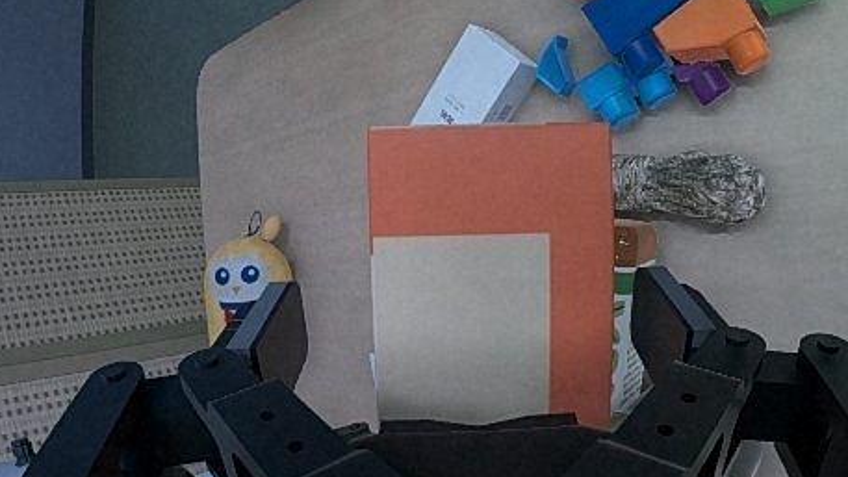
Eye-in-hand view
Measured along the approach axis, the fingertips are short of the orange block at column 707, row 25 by 21.0 cm.
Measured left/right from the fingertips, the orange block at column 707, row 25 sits 15.4 cm right.
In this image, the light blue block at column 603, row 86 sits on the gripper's right.
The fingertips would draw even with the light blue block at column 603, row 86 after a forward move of 25.5 cm.
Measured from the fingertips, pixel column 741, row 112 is 29.1 cm away.
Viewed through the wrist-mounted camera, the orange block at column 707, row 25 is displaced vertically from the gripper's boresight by 8.1 cm up.
